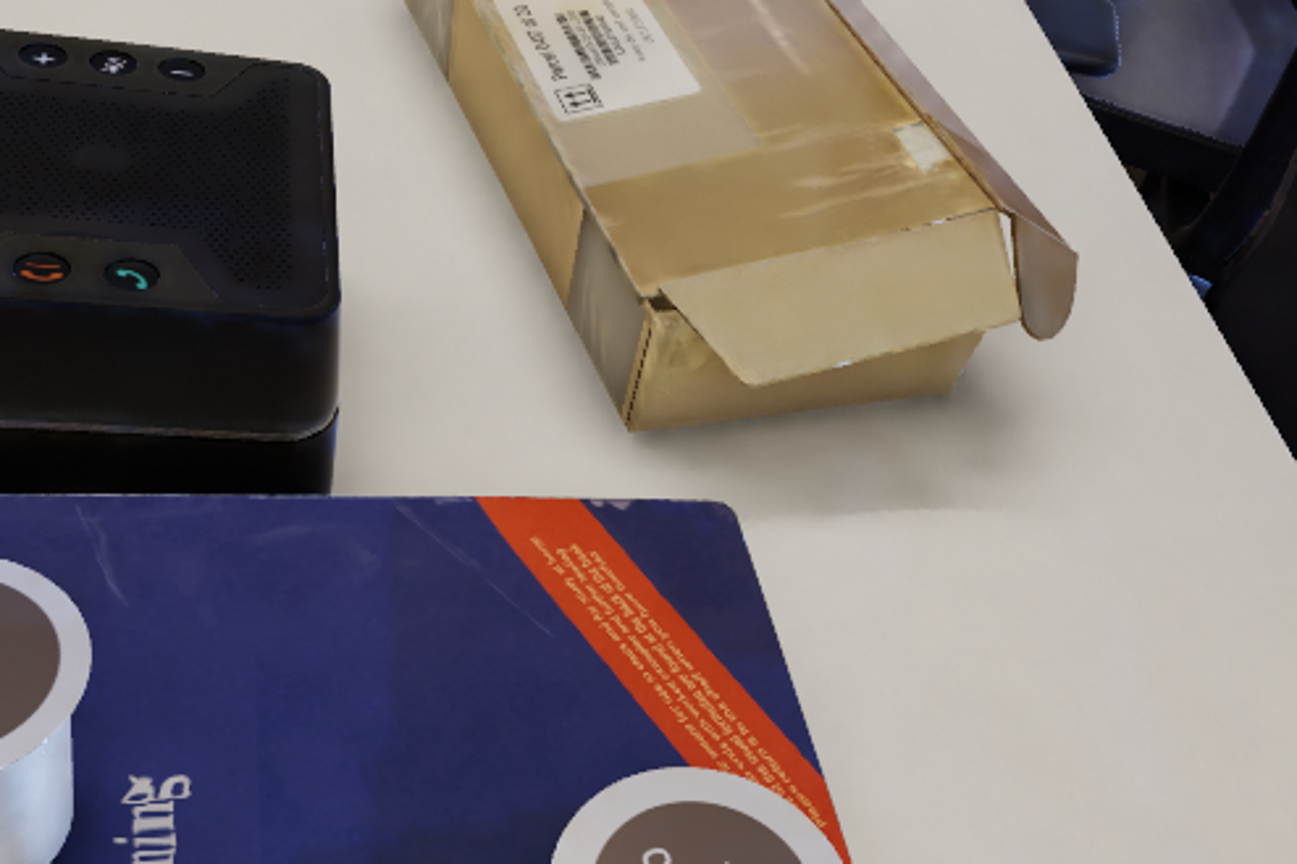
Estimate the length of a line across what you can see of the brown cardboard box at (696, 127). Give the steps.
True span ≈ 14.9 cm
Edges: (520, 219), (884, 30)
Span in pixels = √((884 − 520)² + (219 − 30)²) = 410 px
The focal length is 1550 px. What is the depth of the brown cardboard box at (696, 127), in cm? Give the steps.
Depth = focal length × true span / span in pixels = 1550 × 14.9 / 410 = 56.3 cm
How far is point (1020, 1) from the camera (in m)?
0.769
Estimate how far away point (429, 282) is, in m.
0.505
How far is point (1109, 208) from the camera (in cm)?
64.0
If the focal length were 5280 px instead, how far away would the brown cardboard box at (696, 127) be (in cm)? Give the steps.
Depth = focal length × true span / span in pixels = 5280 × 14.9 / 410 = 191.9 cm
